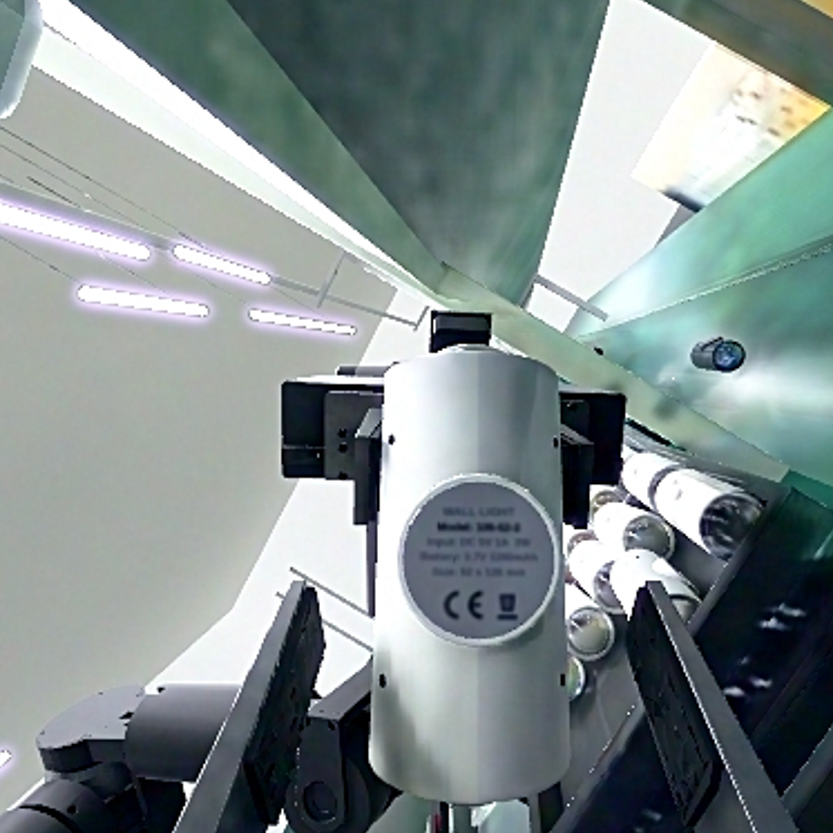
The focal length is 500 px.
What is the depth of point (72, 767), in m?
0.42
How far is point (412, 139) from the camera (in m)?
0.30
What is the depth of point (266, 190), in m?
0.54
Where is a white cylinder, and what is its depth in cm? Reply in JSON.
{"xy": [476, 717], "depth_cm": 11.0}
